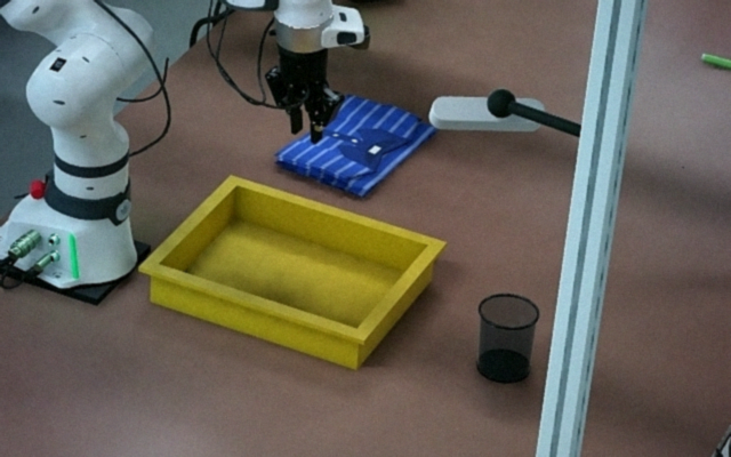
<question>Give the 3D distance separating the shirt at pixel (379, 139) and point (112, 379).
A) 0.8 m B) 0.5 m</question>
<answer>A) 0.8 m</answer>
<question>Give me the depth of the shirt at pixel (379, 139).
A) 10.0 m B) 4.6 m</question>
<answer>B) 4.6 m</answer>
<question>Find the depth of the black pen holder at pixel (499, 328).
A) 2.1 m B) 4.0 m</question>
<answer>B) 4.0 m</answer>
